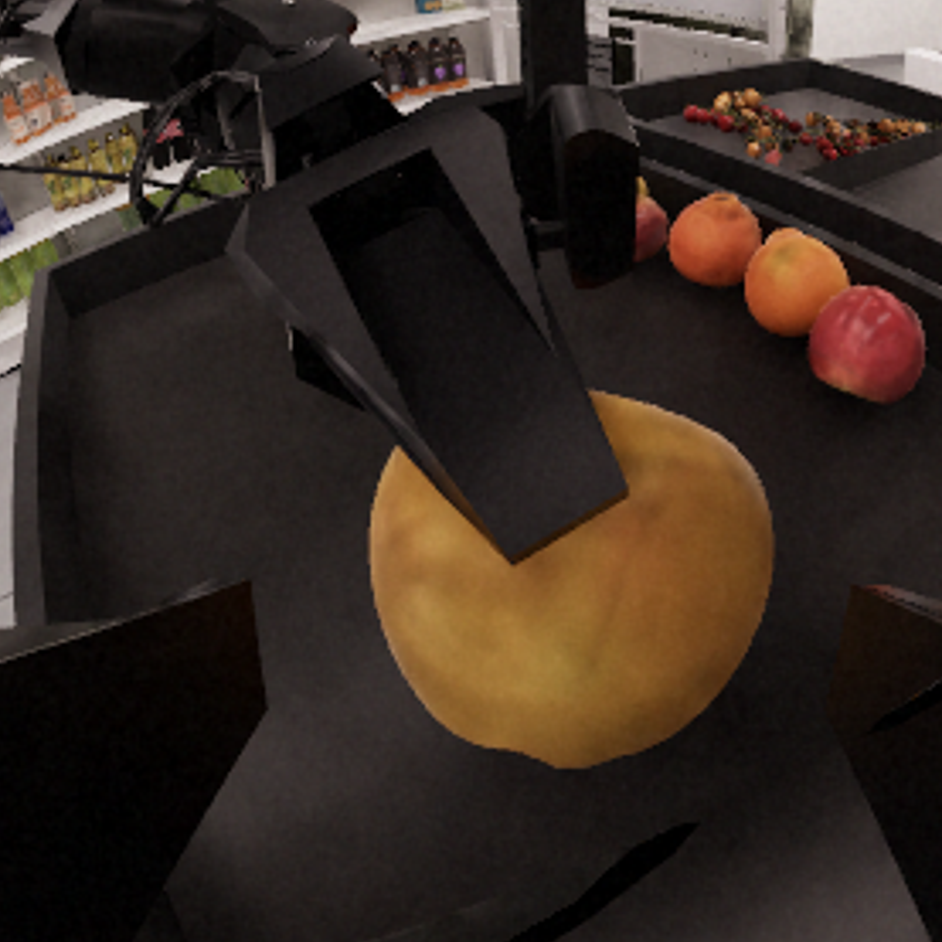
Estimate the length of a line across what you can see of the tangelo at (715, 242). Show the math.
Real size: about 8.9 cm
Opposite edges: (715, 194), (715, 284)
Size in the image = 284 - 194 = 90 px
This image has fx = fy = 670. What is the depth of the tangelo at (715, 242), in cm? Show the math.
Distance from the camera = focal length * real size / size in the image = 670 * 8.9 / 90 = 66.3 cm
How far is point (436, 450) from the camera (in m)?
0.099
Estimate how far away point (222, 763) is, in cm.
7.3
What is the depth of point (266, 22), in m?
0.200
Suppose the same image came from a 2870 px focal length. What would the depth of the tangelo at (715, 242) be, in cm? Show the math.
Distance from the camera = focal length * real size / size in the image = 2870 * 8.9 / 90 = 283.8 cm
